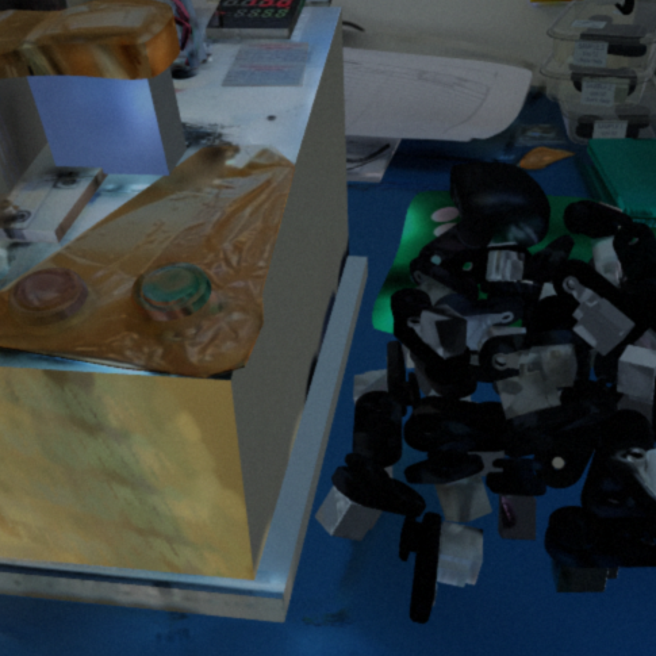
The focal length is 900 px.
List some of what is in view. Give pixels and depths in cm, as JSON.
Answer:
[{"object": "white papers", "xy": [470, 106], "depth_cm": 84.4}]

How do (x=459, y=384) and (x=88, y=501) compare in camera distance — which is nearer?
(x=88, y=501)

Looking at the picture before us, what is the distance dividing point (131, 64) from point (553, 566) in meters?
0.264

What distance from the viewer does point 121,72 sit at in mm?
352

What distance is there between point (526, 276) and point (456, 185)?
12.6 centimetres

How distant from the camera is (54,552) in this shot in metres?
0.375

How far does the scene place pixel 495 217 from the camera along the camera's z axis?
0.601m

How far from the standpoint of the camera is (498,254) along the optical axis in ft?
1.750

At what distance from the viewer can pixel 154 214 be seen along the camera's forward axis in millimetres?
382

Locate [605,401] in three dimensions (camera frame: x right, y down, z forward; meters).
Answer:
(0.119, 0.031, 0.388)

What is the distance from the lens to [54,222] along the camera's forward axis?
0.371m

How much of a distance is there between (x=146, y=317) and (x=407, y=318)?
188mm

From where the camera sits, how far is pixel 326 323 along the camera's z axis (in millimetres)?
521

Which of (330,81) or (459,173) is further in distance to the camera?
(459,173)

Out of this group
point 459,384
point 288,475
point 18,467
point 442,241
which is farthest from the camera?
point 442,241

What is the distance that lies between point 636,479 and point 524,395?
0.060 m

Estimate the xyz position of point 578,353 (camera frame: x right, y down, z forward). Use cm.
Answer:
(11.9, 1.2, 43.0)

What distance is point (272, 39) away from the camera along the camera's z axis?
0.493 meters
